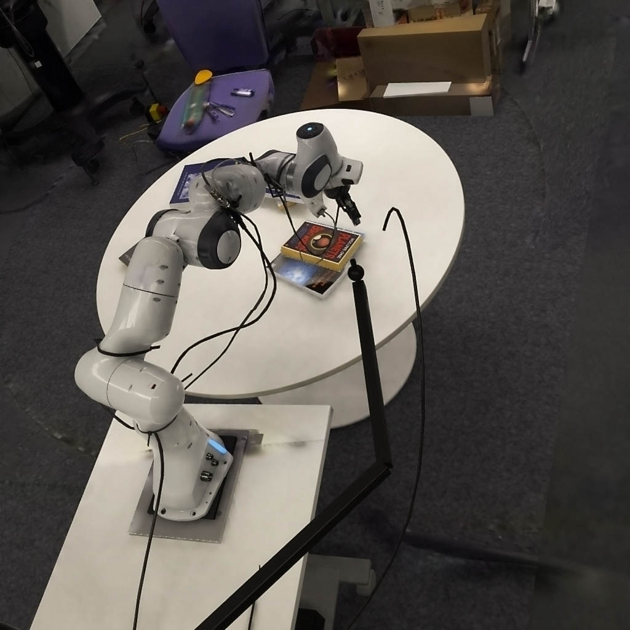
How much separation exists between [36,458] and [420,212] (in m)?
1.87

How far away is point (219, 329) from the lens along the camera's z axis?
1.88m

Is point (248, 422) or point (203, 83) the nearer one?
point (248, 422)

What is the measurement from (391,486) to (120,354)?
1236mm

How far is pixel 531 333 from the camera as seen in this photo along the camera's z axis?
8.027 ft

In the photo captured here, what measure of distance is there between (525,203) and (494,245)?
26.5 centimetres

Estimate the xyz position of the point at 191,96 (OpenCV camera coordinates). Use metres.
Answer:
(-0.567, -1.003, 3.029)

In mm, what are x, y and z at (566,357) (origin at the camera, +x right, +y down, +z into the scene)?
(895, 152, 2346)

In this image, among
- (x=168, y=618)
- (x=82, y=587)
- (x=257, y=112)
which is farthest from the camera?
(x=257, y=112)

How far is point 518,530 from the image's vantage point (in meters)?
2.03

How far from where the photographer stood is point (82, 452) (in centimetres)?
266.5

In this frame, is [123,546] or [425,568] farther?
[425,568]

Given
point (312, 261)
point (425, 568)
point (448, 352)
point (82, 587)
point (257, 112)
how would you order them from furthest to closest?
point (257, 112) → point (448, 352) → point (425, 568) → point (312, 261) → point (82, 587)

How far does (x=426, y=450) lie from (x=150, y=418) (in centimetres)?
127.3

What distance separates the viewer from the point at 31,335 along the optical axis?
3.18 m

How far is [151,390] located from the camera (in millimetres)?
1229

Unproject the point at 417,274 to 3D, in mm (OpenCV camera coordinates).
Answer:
(279, -110, 1793)

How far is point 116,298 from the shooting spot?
208.1 cm

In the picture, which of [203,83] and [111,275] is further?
[203,83]

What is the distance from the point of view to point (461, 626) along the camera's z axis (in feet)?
6.26

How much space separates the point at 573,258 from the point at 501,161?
67.8 centimetres

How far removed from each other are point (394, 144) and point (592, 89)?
1.59m

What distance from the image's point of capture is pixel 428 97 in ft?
10.86
